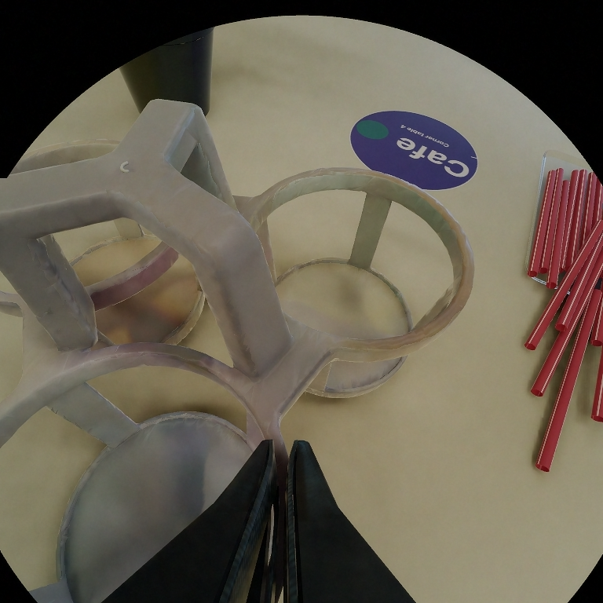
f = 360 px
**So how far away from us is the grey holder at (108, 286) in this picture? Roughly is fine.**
0.13 meters.

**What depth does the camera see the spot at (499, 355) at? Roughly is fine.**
0.22 meters.

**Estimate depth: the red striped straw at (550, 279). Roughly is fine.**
0.24 meters.

